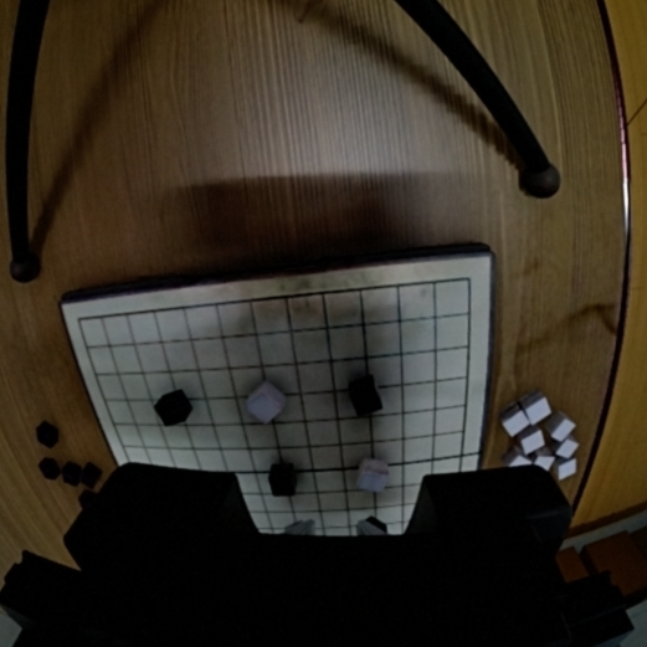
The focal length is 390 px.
The dark cube seen at (x=178, y=412) sits 153 millimeters from the camera.
From the viewpoint of this photo, the small cube seen at (x=369, y=470) is 161 millimeters away.
Pixel (x=97, y=340) sits 155 millimeters from the camera.
